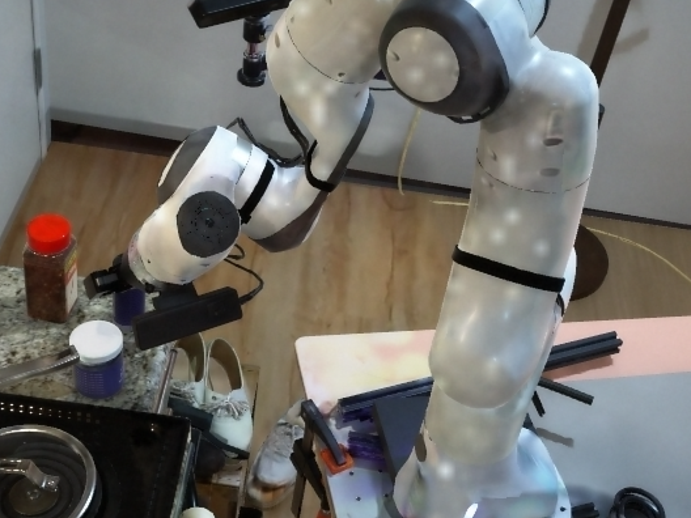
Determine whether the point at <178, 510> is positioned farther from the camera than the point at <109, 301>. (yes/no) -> no
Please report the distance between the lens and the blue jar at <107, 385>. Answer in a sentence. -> It's 4.6 feet away.
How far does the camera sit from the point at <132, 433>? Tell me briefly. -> Around 4.3 feet.
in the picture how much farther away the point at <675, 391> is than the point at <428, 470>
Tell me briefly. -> 1.1 feet, approximately.
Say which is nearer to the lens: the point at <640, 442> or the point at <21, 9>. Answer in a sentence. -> The point at <640, 442> is nearer.
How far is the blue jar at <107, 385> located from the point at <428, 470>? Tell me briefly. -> About 1.4 feet apart.
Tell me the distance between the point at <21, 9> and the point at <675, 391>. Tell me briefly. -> Best guess: 6.1 feet.
